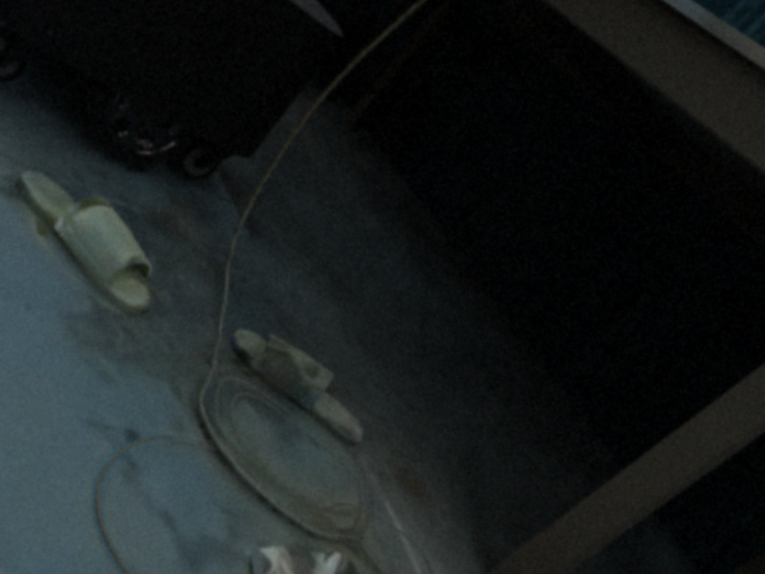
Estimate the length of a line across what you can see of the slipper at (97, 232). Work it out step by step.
True size: about 9.2 cm
Opposite edges: (68, 255), (118, 216)
Apparent size = sqrt((118 - 68)^2 + (255 - 216)^2) = 63 px
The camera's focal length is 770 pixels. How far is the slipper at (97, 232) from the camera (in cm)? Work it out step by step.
Distance from the camera = focal length * true size / apparent size = 770 * 9.2 / 63 = 112.4 cm
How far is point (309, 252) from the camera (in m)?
1.777
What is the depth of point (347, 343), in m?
1.537
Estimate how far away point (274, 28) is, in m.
1.302
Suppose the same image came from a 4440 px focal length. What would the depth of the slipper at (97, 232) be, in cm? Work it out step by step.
Distance from the camera = focal length * true size / apparent size = 4440 * 9.2 / 63 = 648.4 cm
